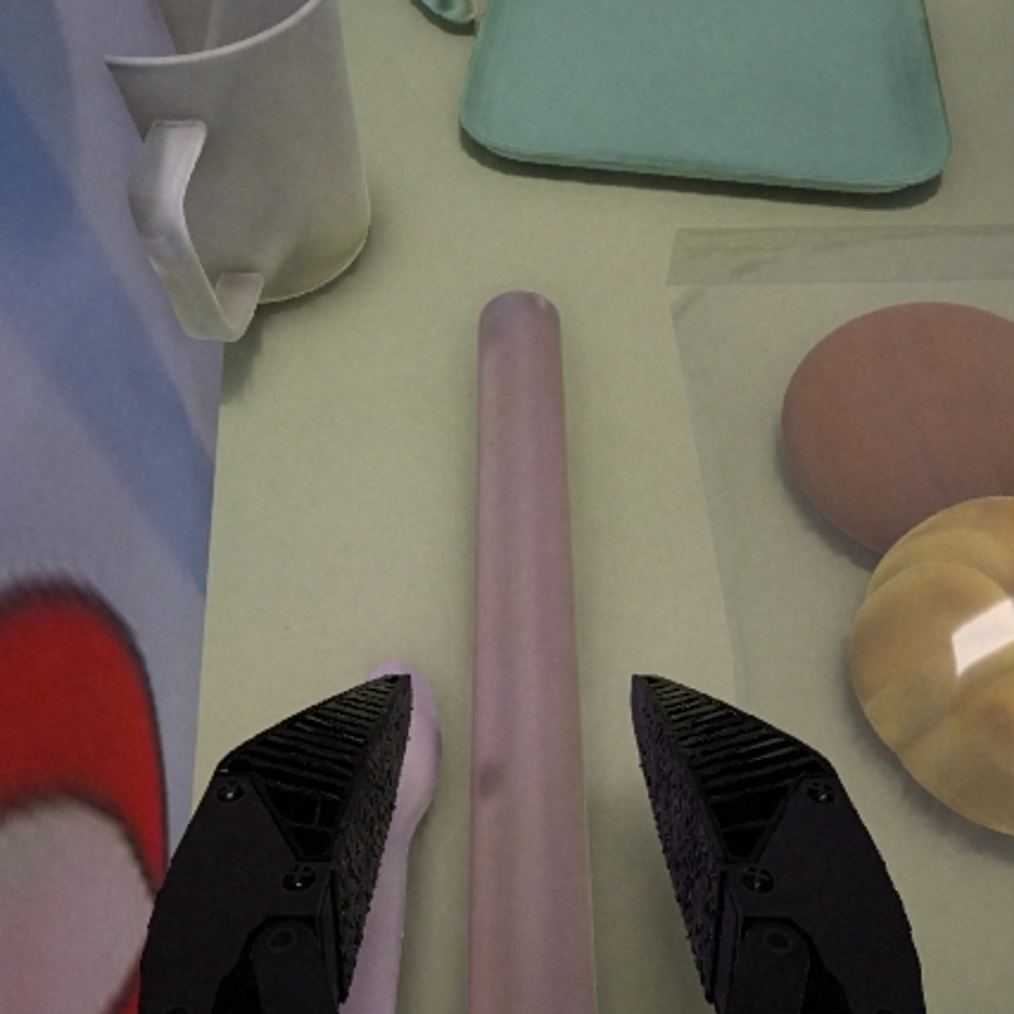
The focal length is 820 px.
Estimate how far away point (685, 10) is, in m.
0.437
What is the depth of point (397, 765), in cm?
17.3
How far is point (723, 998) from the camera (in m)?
0.124
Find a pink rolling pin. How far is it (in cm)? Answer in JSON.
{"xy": [533, 863], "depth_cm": 19.0}
